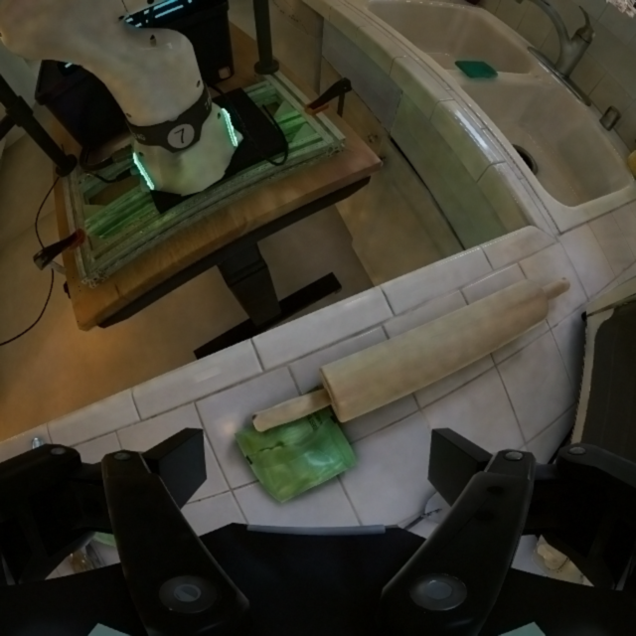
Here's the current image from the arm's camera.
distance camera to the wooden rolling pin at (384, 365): 28.0 cm
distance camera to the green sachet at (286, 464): 29.2 cm
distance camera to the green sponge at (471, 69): 50.4 cm
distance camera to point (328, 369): 28.8 cm
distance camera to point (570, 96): 51.8 cm
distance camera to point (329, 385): 27.5 cm
